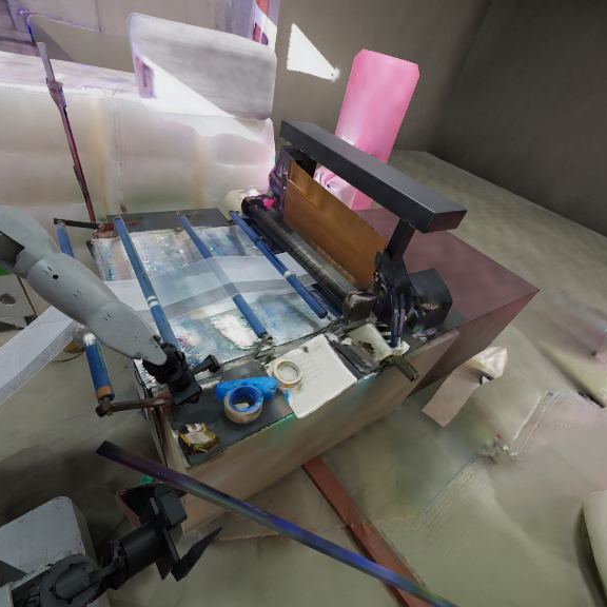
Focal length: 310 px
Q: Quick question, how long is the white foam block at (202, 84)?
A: 668 mm
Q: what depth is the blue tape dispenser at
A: 885 mm
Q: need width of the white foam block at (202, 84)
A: 425 mm
